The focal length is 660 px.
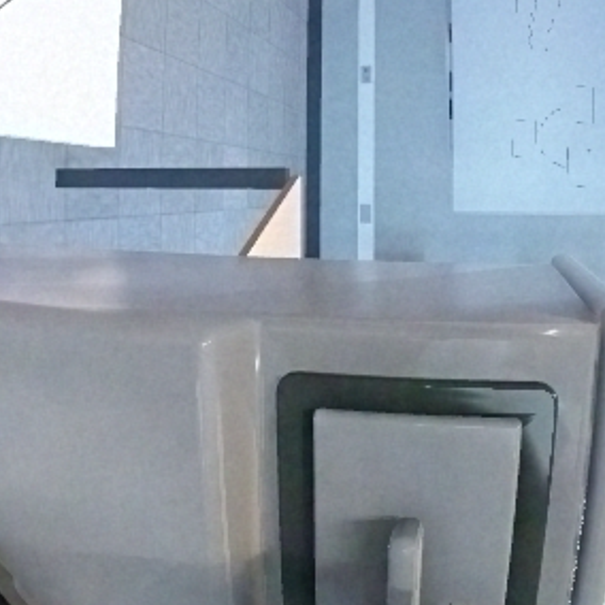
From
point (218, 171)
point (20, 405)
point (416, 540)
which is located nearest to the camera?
point (416, 540)

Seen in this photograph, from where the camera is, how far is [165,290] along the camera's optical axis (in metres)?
0.202

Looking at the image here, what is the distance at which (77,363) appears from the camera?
0.540ft

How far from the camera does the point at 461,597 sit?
0.159 m

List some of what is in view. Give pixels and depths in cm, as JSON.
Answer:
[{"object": "grey washing machine soap drawer", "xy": [454, 497], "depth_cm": 15.4}]

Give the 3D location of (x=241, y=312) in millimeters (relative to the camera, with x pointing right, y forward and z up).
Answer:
(-16, 170, -3)

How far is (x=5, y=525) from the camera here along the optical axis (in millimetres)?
184

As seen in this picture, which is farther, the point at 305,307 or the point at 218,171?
the point at 218,171

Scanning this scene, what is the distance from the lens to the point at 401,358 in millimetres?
160

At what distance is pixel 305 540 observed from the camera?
172mm

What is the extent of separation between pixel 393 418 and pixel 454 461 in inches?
0.71

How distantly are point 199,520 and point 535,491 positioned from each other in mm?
84

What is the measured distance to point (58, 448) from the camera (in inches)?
6.76

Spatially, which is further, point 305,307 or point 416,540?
point 305,307

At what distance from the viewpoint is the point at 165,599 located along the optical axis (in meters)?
0.171

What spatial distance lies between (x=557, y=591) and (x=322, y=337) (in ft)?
0.309

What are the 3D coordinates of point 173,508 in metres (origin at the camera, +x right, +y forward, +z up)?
(-0.033, 0.164, -0.053)
